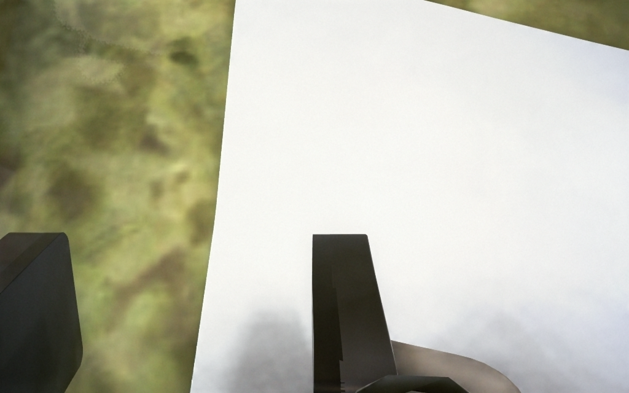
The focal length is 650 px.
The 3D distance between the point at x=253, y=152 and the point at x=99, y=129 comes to 4 cm.
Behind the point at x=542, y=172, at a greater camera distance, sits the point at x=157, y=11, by 3 cm.
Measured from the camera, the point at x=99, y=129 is 15 cm away.
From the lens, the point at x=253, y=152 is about 14 cm away.
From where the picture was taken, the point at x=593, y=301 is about 12 cm away.
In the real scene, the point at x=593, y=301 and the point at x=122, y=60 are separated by 12 cm, point to point.
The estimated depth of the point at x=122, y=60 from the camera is 16 cm.
